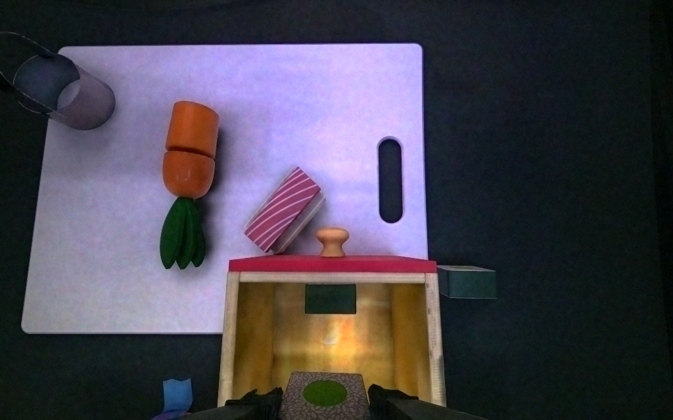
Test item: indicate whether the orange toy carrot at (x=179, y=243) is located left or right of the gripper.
left
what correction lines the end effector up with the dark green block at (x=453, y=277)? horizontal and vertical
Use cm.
right: 9.5, up: 4.2
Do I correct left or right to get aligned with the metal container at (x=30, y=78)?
left
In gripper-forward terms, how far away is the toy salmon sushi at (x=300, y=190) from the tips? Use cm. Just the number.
7.5
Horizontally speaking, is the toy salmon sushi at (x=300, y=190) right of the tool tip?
Nope.
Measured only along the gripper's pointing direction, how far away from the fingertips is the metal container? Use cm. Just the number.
8.4
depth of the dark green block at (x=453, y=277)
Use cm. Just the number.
19.6
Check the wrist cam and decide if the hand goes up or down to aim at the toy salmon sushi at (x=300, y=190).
up
